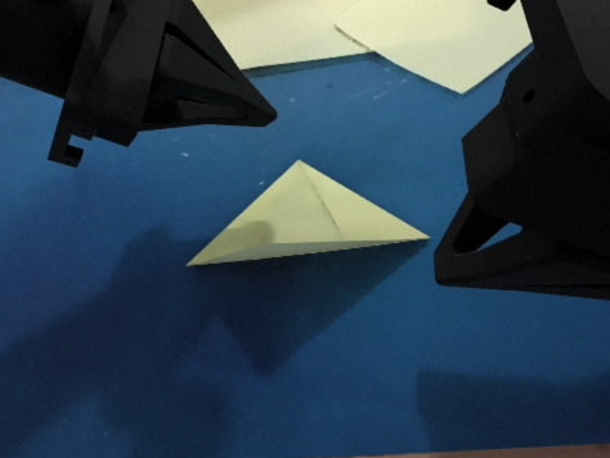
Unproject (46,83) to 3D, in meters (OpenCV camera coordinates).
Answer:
(-0.109, -0.061, 0.166)

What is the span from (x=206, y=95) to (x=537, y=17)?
0.14 m

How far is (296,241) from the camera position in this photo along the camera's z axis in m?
0.26

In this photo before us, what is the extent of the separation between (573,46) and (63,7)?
0.17m

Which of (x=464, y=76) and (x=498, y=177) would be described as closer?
(x=498, y=177)

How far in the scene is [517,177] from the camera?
0.254 ft

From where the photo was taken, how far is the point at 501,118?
8.3 cm

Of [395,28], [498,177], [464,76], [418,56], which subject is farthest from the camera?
[395,28]

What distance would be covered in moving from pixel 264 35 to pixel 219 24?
0.215ft

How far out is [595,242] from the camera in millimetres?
90

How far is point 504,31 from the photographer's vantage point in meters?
0.32

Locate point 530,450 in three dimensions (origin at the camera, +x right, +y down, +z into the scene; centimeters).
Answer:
(8.9, 8.9, 18.1)

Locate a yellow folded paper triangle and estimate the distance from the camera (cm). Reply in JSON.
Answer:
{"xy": [312, 206], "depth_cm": 27.1}

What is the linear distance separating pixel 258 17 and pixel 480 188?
0.40 meters

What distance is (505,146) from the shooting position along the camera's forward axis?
0.260 feet

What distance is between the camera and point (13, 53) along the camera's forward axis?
5.97 inches

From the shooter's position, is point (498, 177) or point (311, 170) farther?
point (311, 170)

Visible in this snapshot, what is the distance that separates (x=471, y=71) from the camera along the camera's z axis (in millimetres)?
310
